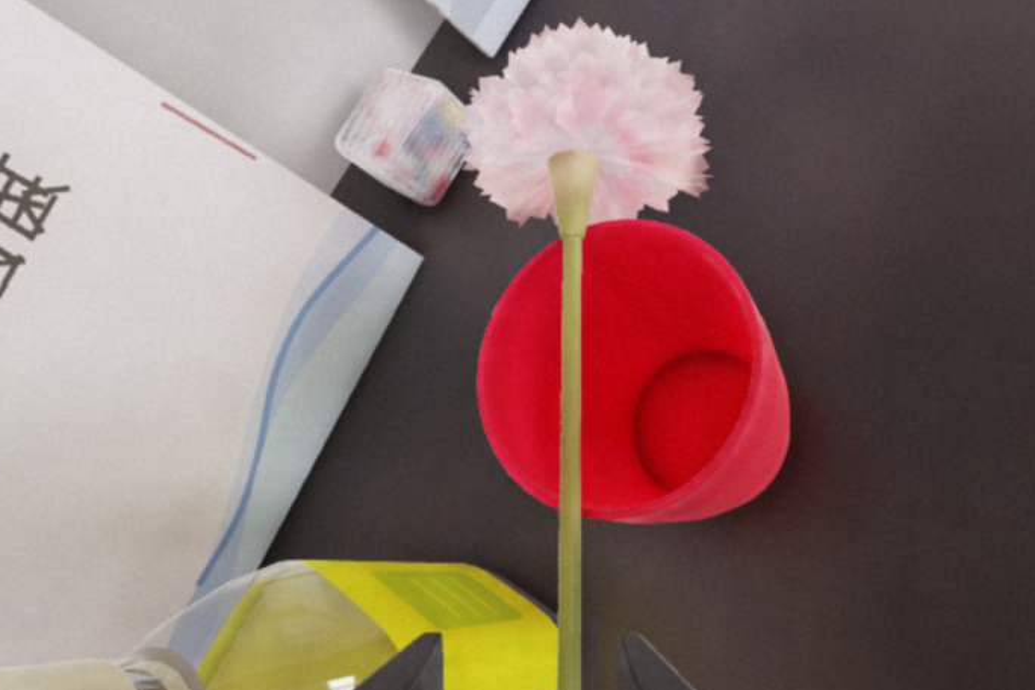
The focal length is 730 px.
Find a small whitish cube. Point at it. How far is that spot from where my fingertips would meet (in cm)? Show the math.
Where the fingertips would meet: pixel (530, 671), depth ≈ 10.6 cm
Small whitish cube: pixel (422, 132), depth ≈ 31.5 cm
Forward = object depth - fingertip depth = 31.5 - 10.6 = 20.9 cm
Right of the fingertips ≈ -5.4 cm
Down from the fingertips ≈ -11.0 cm
Distance = sqrt(forward^2 + right^2 + down^2) = sqrt(20.9^2 + (-5.4)^2 + (-11.0)^2) = 24.2 cm
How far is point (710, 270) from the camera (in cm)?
18.5
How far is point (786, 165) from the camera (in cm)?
27.2
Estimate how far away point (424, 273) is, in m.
0.327
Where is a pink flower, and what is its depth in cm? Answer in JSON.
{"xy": [584, 153], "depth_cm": 18.7}
